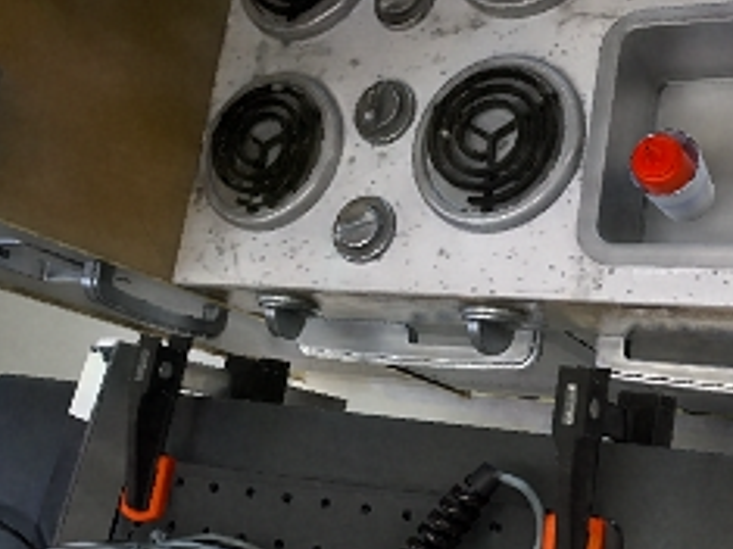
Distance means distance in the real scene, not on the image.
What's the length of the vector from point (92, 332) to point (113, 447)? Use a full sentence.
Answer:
Point (92, 332) and point (113, 447) sit about 43.7 inches from each other.
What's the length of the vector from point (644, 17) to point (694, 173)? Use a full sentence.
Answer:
Point (644, 17) and point (694, 173) sit about 4.7 inches from each other.
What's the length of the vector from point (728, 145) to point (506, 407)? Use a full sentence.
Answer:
Point (728, 145) and point (506, 407) sit about 25.1 inches from each other.
